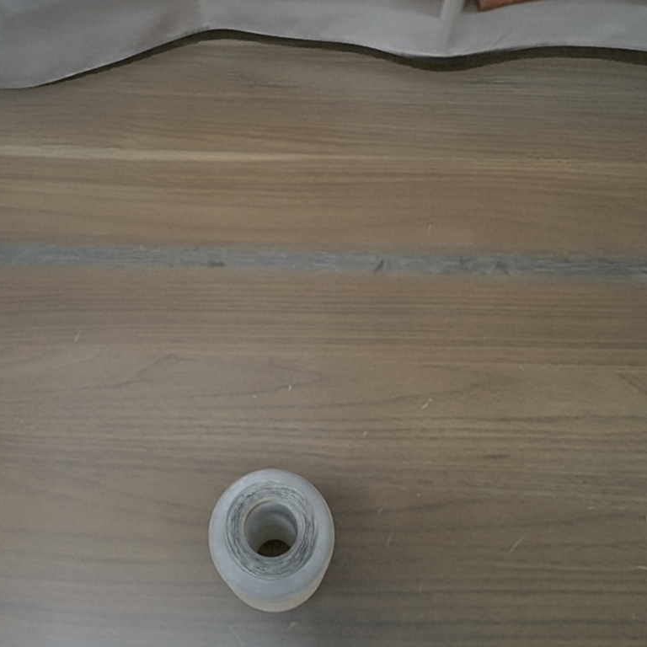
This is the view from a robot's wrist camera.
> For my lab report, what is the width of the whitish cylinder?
50 millimetres
